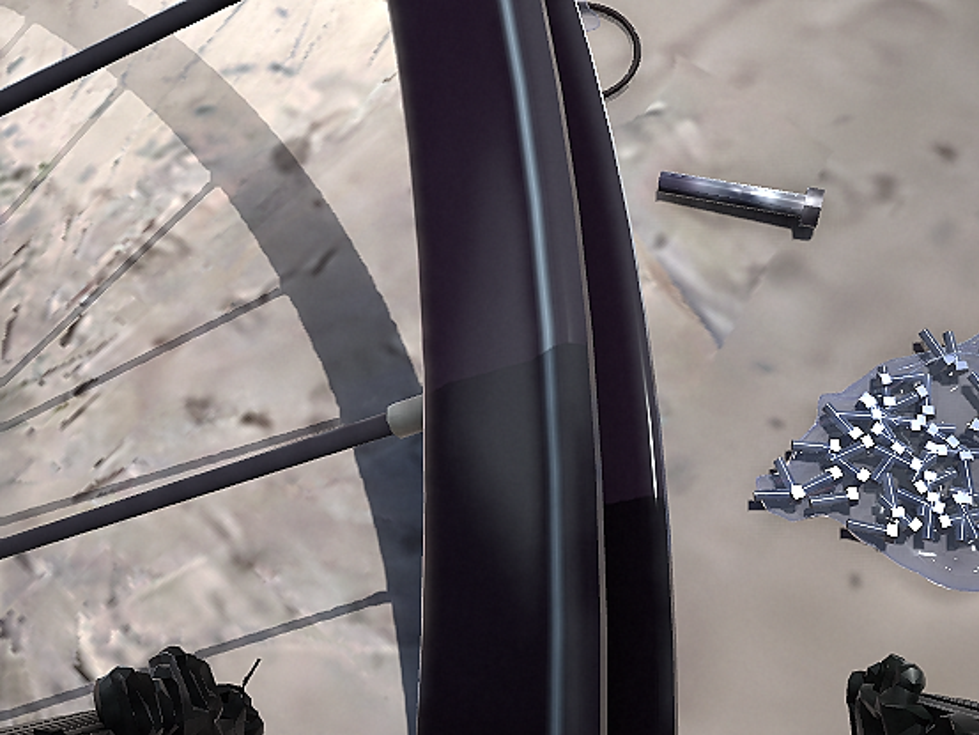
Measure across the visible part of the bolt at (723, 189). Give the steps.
Real span ≈ 4.6 cm
Opposite edges: (660, 177), (821, 209)
Apparent span = √((821 - 660)² + (209 - 177)²) = 164 px
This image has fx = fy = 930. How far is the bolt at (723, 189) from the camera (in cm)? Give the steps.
Depth = focal length × real span / apparent span = 930 × 4.6 / 164 = 26.1 cm
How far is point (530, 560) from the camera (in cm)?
6.0
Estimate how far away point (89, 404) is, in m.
0.26
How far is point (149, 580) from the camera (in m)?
0.24
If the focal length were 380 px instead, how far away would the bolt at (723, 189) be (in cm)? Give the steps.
Depth = focal length × real span / apparent span = 380 × 4.6 / 164 = 10.7 cm
